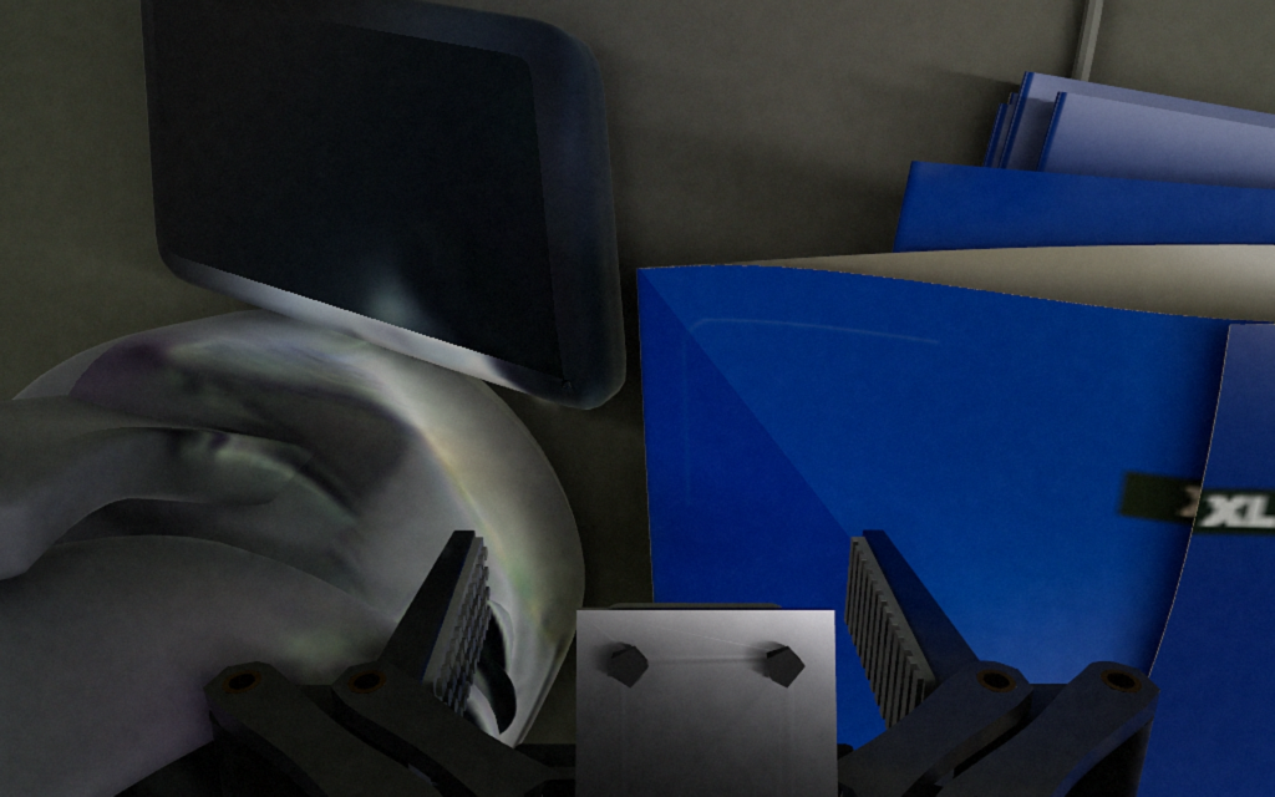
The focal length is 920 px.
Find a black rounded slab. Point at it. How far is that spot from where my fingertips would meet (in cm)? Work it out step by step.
Where the fingertips would meet: pixel (666, 550), depth ≈ 22.3 cm
Black rounded slab: pixel (304, 117), depth ≈ 29.3 cm
Ahead = object depth - fingertip depth = 29.3 - 22.3 = 7.0 cm
Right of the fingertips ≈ -11.3 cm
Down from the fingertips ≈ -12.7 cm
Distance = √(ahead² + right² + down²) = √(7.0² + (-11.3)² + (-12.7)²) = 18.4 cm
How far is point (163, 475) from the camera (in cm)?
23.7
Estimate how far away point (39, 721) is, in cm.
14.1
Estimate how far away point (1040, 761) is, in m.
0.131
